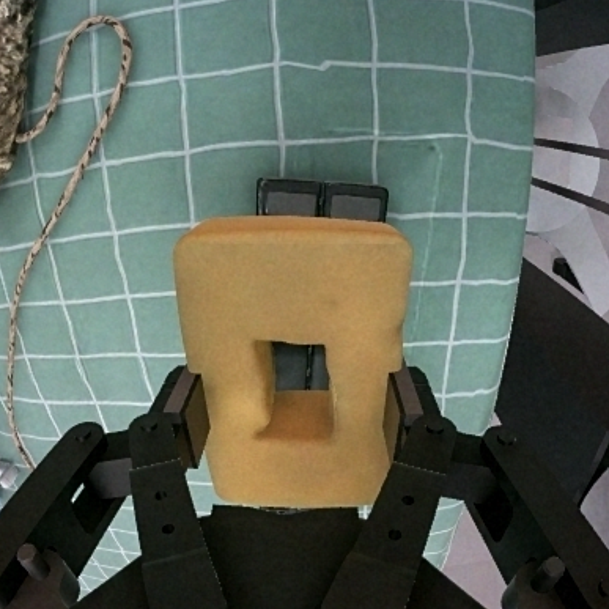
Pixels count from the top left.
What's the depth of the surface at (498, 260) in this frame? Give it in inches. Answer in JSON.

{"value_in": 8.4}

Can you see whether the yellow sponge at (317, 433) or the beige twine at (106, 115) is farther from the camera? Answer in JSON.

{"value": "beige twine"}

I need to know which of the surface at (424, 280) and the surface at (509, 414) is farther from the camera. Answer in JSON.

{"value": "surface at (509, 414)"}

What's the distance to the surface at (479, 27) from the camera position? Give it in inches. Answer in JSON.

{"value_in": 6.4}

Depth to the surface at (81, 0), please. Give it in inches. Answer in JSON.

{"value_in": 6.1}

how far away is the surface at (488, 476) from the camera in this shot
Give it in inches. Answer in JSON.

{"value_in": 3.6}

